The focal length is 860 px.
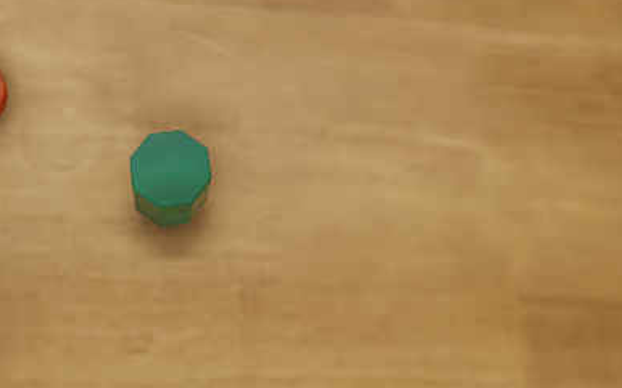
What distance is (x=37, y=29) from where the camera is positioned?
1.485 ft

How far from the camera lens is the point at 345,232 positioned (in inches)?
17.74

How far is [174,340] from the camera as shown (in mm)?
420

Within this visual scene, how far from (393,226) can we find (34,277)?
185 millimetres

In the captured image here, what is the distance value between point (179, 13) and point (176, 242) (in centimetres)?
13.0

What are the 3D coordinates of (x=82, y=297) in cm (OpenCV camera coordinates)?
(-11.2, 5.1, 41.8)

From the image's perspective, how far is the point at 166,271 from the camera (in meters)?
0.429

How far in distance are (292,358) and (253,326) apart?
0.025 meters

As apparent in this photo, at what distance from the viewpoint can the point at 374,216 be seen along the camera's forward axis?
0.456 metres

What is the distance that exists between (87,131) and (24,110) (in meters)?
0.035

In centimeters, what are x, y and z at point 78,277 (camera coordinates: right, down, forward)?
(-11.5, 4.2, 42.0)

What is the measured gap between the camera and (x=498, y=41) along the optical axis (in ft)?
1.636

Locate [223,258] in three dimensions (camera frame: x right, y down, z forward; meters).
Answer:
(-0.045, 0.033, 0.436)

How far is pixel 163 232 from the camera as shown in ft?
1.423

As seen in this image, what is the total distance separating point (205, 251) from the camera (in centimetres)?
43.5

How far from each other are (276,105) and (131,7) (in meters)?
0.098

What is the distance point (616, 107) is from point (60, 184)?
311 millimetres

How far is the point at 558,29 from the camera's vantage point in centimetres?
50.7
